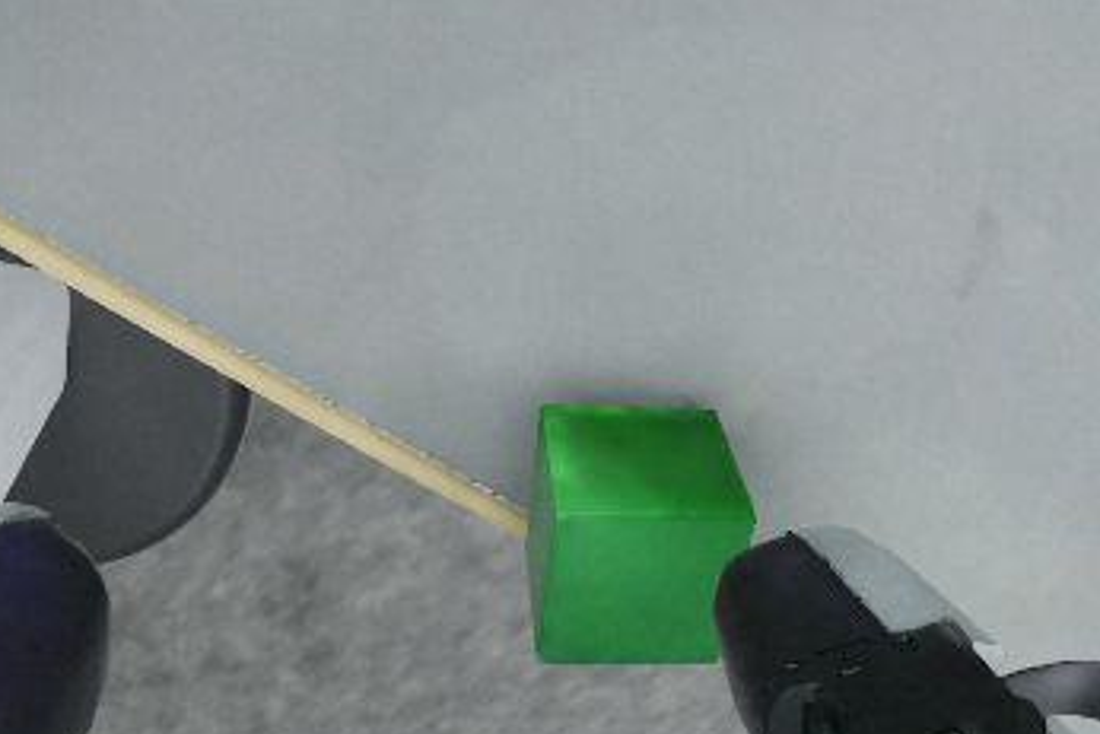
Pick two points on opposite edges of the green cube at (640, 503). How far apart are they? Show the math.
True span ≈ 5.4 cm
Endpoints: (640, 407), (640, 663)
Span in the image = 663 - 407 = 256 px
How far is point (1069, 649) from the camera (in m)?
0.276
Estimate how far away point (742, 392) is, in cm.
23.3
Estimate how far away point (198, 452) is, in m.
0.910
